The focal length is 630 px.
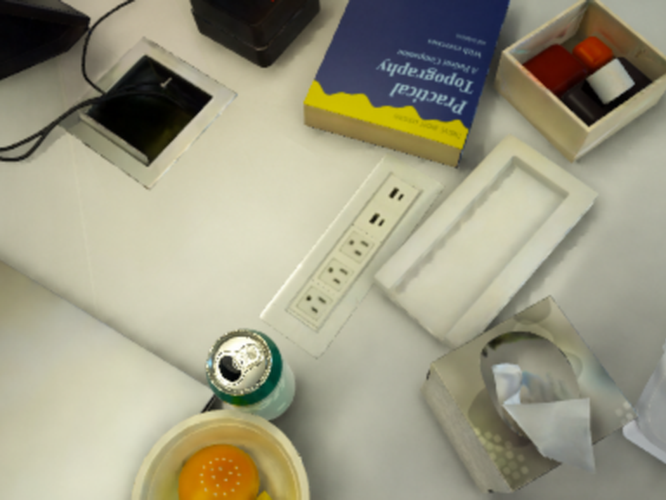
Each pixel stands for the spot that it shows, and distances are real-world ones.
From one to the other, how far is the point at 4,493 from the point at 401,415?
365 millimetres

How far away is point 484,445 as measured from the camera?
47.2 centimetres

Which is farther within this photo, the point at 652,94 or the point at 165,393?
the point at 652,94

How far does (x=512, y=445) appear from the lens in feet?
1.543

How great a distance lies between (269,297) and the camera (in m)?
0.666

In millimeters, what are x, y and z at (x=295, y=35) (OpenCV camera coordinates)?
(-47, -266, 788)

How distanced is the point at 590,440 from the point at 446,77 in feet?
1.364

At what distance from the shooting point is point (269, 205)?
70.7 cm

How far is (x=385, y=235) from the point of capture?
2.241 feet

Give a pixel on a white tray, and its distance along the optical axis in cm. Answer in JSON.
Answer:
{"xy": [496, 236], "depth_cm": 66.3}

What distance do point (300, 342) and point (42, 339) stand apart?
0.855ft

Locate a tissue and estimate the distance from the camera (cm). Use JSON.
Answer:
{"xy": [557, 440], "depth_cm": 44.5}

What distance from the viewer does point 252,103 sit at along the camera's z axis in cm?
76.2

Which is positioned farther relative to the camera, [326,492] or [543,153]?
[543,153]

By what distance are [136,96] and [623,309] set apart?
25.14 inches

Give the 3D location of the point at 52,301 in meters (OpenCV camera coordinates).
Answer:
(-0.293, 0.054, 0.660)

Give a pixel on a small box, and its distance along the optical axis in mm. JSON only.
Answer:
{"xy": [559, 124], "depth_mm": 677}

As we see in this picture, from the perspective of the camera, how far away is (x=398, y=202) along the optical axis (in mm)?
697

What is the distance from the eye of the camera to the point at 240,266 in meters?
0.682

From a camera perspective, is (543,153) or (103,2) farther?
(103,2)
